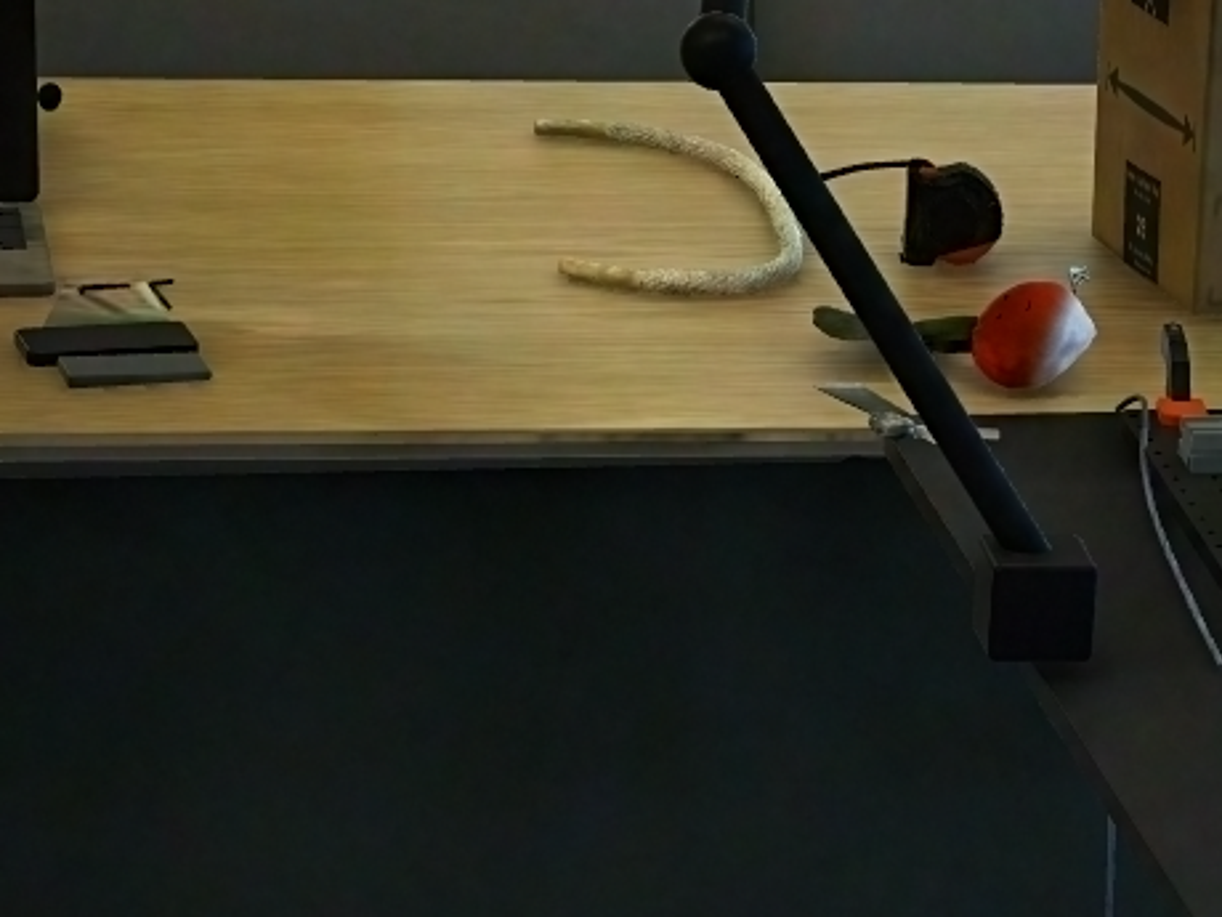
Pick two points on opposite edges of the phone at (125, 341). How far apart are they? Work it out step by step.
Physical size ~ 11.8 cm
Endpoints: (16, 348), (196, 338)
Apparent size = sqrt((196 - 16)**2 + (348 - 338)**2) = 180 px
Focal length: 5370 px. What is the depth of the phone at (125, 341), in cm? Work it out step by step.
Depth = focal length * physical size / apparent size = 5370 * 11.8 / 180 = 352.0 cm
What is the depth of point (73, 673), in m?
4.575
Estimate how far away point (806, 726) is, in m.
4.740
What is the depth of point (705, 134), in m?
4.203
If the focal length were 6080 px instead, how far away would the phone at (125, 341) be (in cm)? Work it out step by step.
Depth = focal length * physical size / apparent size = 6080 * 11.8 / 180 = 398.6 cm
